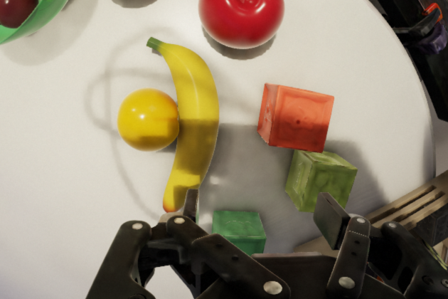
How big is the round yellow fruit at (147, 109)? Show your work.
Physical size ≈ 6.0 cm
Edges: (147, 86), (147, 152)
Size in pixels = 152 - 86 = 66 px
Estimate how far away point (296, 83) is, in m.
0.243
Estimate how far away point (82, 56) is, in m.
0.230
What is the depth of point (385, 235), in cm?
10.8
